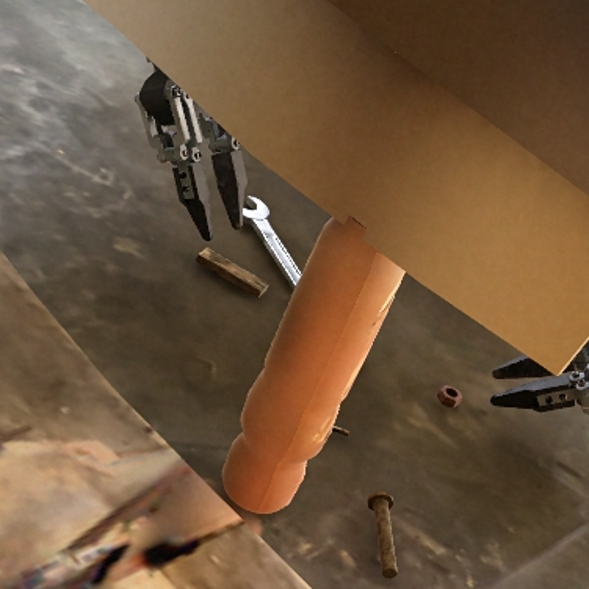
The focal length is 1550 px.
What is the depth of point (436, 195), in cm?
83.6
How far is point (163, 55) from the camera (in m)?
0.94
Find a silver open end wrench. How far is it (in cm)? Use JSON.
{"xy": [285, 267], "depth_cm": 121.9}
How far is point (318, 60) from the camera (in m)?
0.87
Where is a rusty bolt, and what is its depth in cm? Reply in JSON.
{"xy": [387, 566], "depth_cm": 97.6}
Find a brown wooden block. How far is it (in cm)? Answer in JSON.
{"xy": [231, 268], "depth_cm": 118.5}
